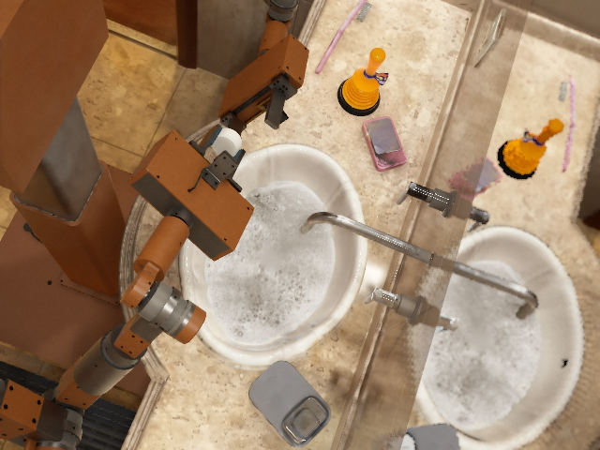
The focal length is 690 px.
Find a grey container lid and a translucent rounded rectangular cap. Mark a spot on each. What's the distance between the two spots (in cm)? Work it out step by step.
Grey container lid: at (285, 391), depth ≈ 120.3 cm
Translucent rounded rectangular cap: at (310, 413), depth ≈ 117.9 cm
Offset across the image ≈ 5.4 cm
Depth offset = 120.3 - 117.9 = 2.4 cm
Distance = √(offset across the image² + depth offset²) = √(5.4² + 2.4²) = 5.9 cm
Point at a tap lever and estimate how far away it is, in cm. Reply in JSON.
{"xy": [411, 187], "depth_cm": 116.4}
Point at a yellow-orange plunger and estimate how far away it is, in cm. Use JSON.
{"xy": [365, 91], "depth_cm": 148.6}
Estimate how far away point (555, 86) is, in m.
0.845
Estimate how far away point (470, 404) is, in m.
0.716
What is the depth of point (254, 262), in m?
1.495
